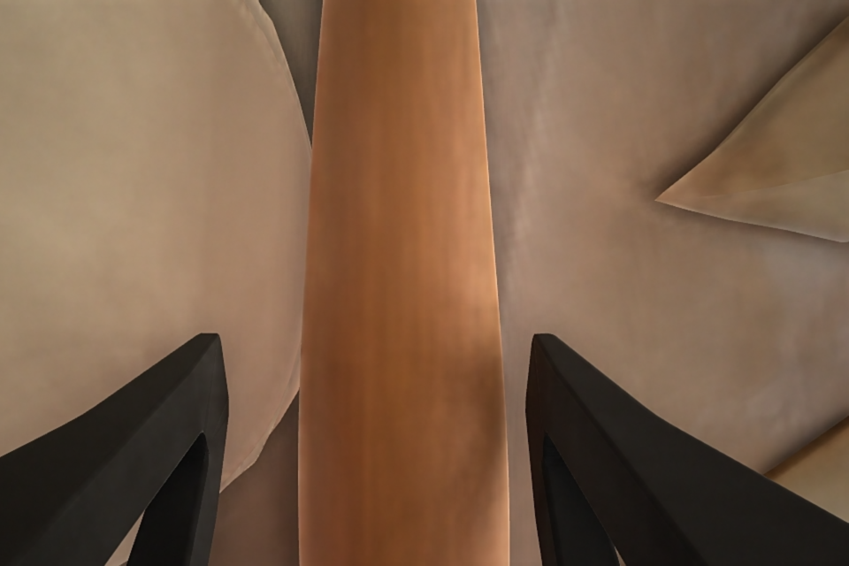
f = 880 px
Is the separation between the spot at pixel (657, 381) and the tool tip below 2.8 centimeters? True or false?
False.
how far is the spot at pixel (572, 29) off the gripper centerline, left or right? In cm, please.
Approximately 3.1 centimeters to the right.
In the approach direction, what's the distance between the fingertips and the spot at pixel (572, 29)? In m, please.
0.038 meters or so.
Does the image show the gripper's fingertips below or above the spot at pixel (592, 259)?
In the image, the gripper's fingertips are below the spot at pixel (592, 259).
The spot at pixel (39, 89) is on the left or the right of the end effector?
Left, as far as I can tell.
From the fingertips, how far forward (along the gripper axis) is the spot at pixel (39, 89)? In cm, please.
Something like 1.4 centimeters.
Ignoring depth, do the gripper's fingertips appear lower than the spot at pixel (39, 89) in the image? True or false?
True.
